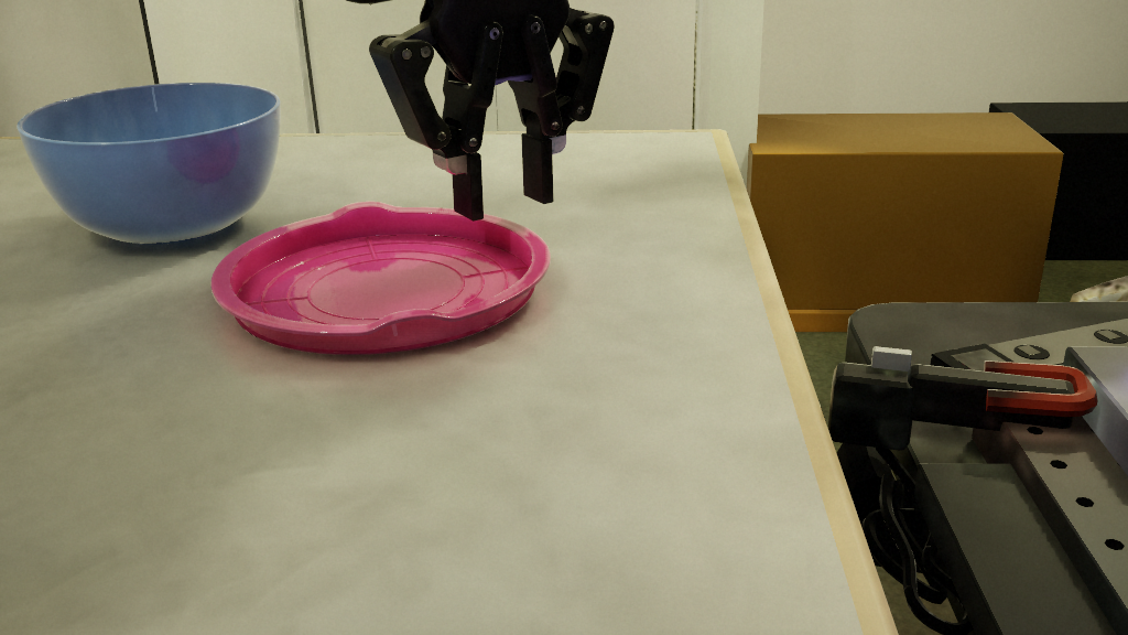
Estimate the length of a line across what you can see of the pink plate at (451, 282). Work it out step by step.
Real size ≈ 17.1 cm
Opposite edges: (211, 277), (543, 277)
Apparent size = 543 − 211 = 332 px
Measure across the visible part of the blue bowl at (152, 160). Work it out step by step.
Real size ≈ 13.3 cm
Opposite edges: (37, 175), (277, 153)
Apparent size = √((277 − 37)² + (175 − 153)²) = 241 px
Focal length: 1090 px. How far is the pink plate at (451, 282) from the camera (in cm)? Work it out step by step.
Distance = focal length × real size / apparent size = 1090 × 17.1 / 332 = 56.1 cm
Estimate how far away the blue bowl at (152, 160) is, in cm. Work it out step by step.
Distance = focal length × real size / apparent size = 1090 × 13.3 / 241 = 60.2 cm
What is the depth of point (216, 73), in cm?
220.4
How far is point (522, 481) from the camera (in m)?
0.413
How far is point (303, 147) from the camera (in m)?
0.848
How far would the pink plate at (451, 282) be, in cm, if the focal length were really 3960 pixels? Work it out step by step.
Distance = focal length × real size / apparent size = 3960 × 17.1 / 332 = 204.0 cm
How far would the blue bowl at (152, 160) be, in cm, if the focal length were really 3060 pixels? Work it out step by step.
Distance = focal length × real size / apparent size = 3060 × 13.3 / 241 = 168.9 cm
